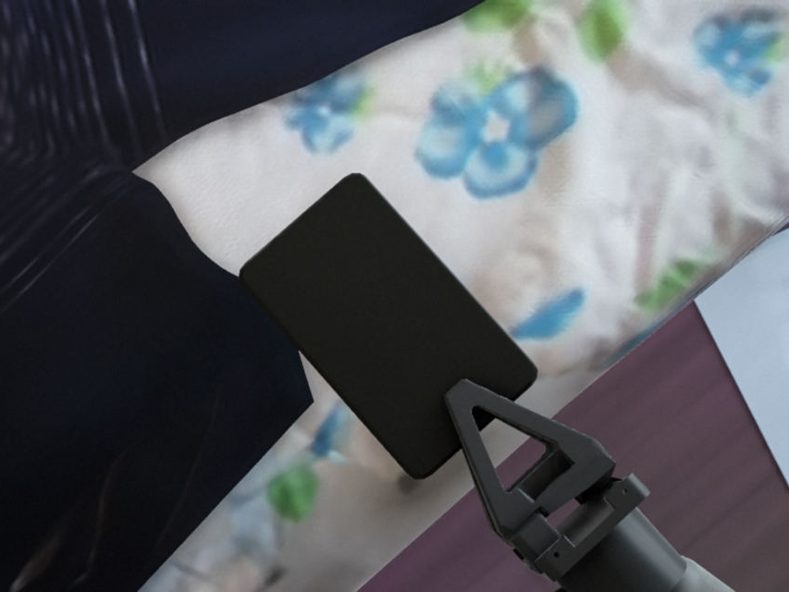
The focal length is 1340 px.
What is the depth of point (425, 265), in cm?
71.2
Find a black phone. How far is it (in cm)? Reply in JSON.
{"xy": [400, 372], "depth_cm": 70.5}
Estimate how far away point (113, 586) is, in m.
0.76
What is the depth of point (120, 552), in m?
0.76
